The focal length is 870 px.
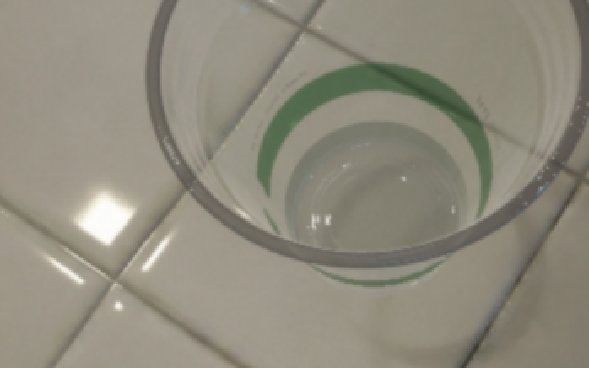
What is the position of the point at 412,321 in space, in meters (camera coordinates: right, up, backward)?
(0.037, -0.043, -0.274)

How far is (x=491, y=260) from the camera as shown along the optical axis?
0.913 ft

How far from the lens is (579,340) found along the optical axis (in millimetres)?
266

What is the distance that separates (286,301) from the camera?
0.922 feet

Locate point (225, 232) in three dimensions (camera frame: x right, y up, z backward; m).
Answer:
(-0.023, -0.016, -0.292)

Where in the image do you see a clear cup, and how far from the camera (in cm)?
(353, 5), 23.6 cm

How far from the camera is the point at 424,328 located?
0.273 meters

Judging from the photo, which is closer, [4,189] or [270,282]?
[270,282]

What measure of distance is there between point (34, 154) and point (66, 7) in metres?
0.061

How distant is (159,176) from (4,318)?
71 mm

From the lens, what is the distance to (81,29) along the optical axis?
32.8 centimetres

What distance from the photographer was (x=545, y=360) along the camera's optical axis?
265 millimetres

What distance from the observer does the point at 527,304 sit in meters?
0.272

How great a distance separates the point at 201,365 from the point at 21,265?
0.074 m

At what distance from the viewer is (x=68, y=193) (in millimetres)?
304

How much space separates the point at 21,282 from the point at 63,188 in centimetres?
3.6
